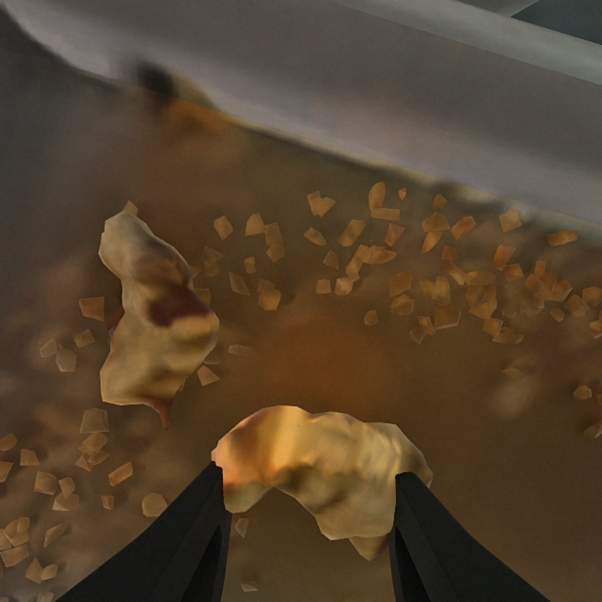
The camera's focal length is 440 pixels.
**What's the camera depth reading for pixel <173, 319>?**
roughly 12 cm

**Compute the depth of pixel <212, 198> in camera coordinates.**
roughly 13 cm

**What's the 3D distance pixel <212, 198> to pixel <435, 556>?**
roughly 11 cm

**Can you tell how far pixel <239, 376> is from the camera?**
roughly 14 cm

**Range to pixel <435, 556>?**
roughly 7 cm

